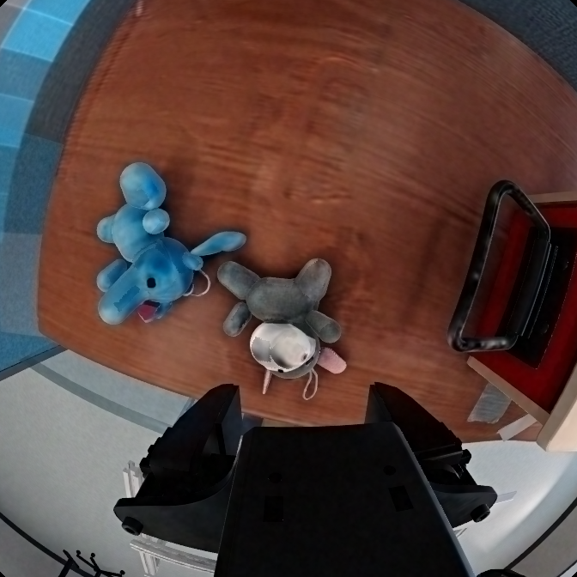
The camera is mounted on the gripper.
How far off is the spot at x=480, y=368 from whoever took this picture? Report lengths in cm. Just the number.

15.4

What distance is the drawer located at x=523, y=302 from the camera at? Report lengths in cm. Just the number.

12.1

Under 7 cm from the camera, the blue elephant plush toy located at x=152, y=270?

No.

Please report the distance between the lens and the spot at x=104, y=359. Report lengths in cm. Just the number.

17.5

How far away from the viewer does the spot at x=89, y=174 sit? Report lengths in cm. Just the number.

15.0

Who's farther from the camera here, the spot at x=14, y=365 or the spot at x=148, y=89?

spot at x=14, y=365

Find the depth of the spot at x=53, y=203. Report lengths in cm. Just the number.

15.2

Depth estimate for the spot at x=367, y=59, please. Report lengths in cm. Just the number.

13.7

